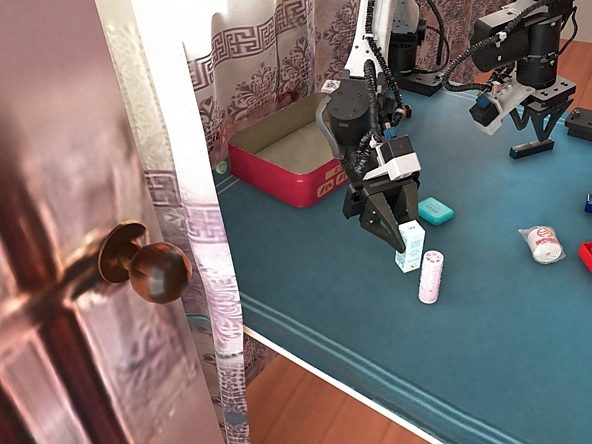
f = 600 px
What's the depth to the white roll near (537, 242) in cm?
I'd say 82.5 centimeters.
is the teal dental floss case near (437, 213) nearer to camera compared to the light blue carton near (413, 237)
No
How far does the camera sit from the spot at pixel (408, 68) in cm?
Looks like 126.7 centimeters.
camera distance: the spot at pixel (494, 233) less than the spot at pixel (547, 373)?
No
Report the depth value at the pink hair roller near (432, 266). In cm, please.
Its depth is about 74.4 centimeters.
